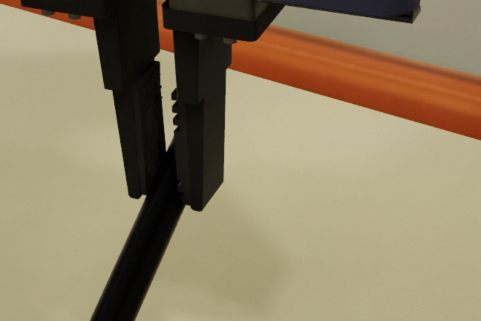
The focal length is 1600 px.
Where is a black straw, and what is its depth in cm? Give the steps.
Location: (122, 281)
Opposite edges: (131, 228), (167, 245)
Size in the image = √((167 - 131)² + (245 - 228)²) = 40 px
Physical size ≈ 1.1 cm
Distance = focal length · physical size / size in the image = 1600 · 1.1 / 40 = 44.0 cm
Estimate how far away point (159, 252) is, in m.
0.446
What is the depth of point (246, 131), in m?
0.728
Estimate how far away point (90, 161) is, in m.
0.705
